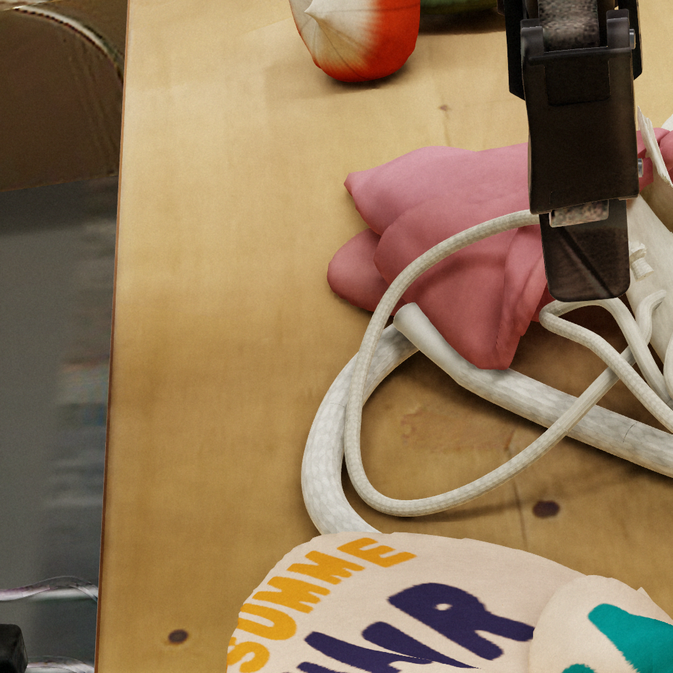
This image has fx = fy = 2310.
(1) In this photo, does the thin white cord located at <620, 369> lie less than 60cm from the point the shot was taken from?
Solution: Nope.
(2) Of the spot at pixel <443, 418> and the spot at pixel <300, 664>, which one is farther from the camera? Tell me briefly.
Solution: the spot at pixel <443, 418>
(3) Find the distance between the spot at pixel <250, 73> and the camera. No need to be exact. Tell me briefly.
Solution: Looks like 107cm.
